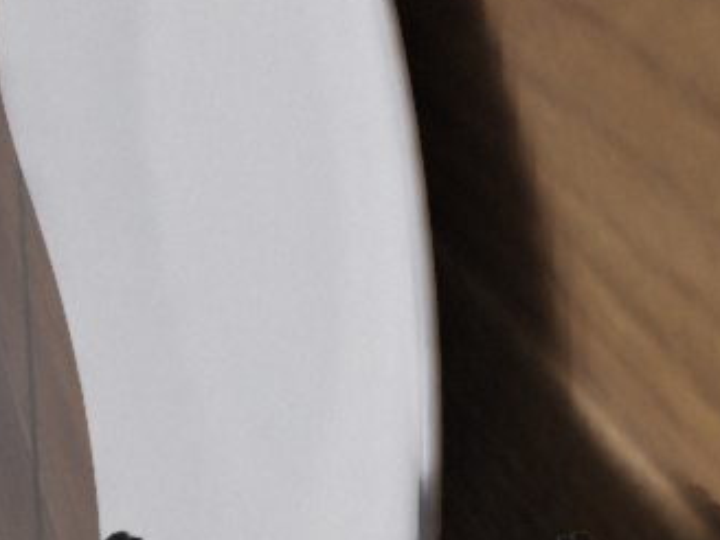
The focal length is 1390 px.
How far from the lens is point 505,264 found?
15.8 cm

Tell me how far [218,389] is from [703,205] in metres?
0.17

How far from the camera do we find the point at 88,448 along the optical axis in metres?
0.46

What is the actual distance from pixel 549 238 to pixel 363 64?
0.03 meters

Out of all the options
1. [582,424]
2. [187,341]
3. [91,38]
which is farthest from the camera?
[91,38]

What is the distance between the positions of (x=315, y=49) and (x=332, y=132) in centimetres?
1.3

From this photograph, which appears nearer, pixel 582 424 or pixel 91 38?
pixel 582 424

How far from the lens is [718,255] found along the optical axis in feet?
0.39

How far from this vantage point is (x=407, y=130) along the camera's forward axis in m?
0.14

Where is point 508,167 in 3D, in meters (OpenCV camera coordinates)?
(0.017, -0.011, 0.154)

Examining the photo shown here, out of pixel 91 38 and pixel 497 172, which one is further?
pixel 91 38

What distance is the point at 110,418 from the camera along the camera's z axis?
32.6cm

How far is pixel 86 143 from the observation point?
13.01 inches

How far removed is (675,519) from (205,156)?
14.8 centimetres

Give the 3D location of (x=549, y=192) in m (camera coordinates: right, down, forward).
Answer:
(0.020, -0.008, 0.146)

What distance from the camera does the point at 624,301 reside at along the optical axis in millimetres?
135

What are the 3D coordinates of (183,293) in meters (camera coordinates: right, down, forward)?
(-0.037, 0.005, 0.291)

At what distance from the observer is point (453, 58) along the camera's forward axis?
164 mm

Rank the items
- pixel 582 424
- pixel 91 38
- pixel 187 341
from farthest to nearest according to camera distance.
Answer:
pixel 91 38
pixel 187 341
pixel 582 424

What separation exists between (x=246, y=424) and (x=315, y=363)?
46 mm

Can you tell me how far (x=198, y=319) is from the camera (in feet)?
0.92

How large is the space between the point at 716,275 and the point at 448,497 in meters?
0.07

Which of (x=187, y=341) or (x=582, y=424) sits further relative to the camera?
(x=187, y=341)
